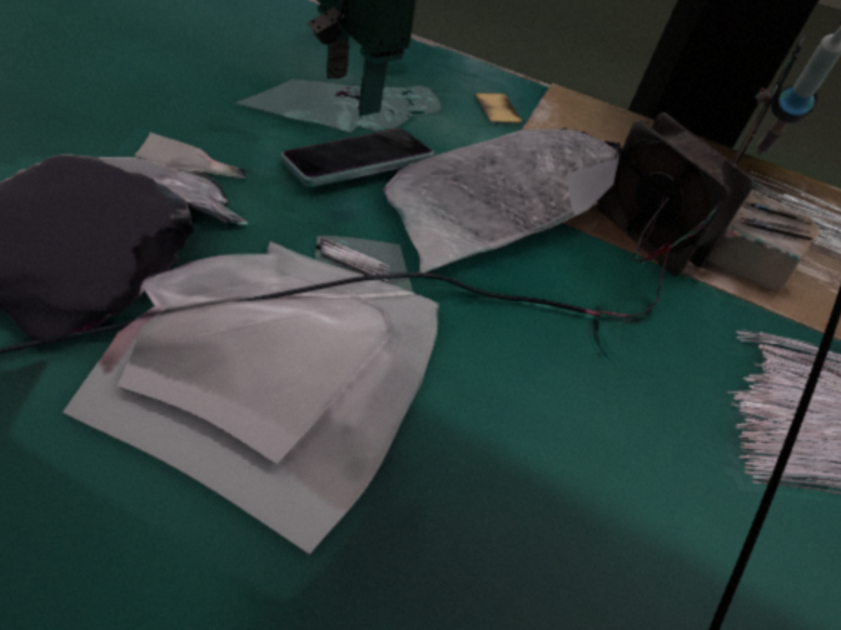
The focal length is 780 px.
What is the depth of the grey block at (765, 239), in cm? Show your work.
True size ~ 7.5 cm
Edge pixels: (746, 279), (779, 214)
Size in pixels = sqrt((779 - 746)**2 + (279 - 214)**2) = 73 px
Distance from the camera = focal length * true size / size in pixels = 780 * 7.5 / 73 = 80.1 cm
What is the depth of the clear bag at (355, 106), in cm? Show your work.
True size ~ 24.7 cm
Edge pixels: (240, 100), (435, 111)
Size in pixels = sqrt((435 - 240)**2 + (111 - 100)**2) = 195 px
Distance from the camera = focal length * true size / size in pixels = 780 * 24.7 / 195 = 98.8 cm
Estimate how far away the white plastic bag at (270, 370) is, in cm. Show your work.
True size ~ 24.0 cm
Edge pixels: (151, 301), (392, 440)
Size in pixels = sqrt((392 - 151)**2 + (440 - 301)**2) = 278 px
Distance from the camera = focal length * true size / size in pixels = 780 * 24.0 / 278 = 67.3 cm
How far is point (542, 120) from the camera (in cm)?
99.4
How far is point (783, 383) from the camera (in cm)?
69.4
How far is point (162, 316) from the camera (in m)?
0.676
